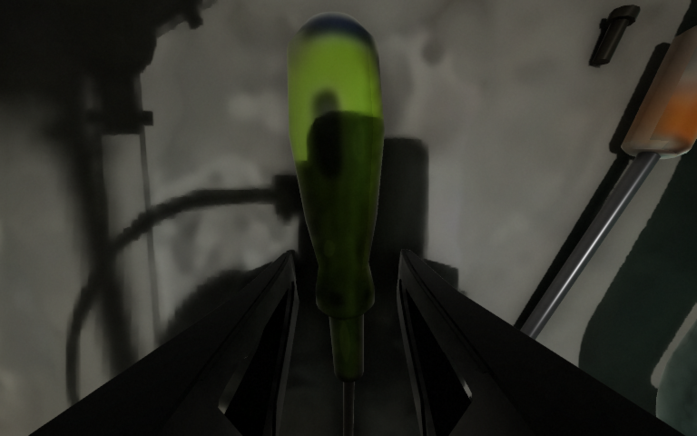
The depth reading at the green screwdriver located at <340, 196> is 7.1 cm.
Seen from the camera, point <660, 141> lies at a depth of 8.3 cm.
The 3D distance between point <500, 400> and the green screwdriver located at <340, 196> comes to 5.6 cm.
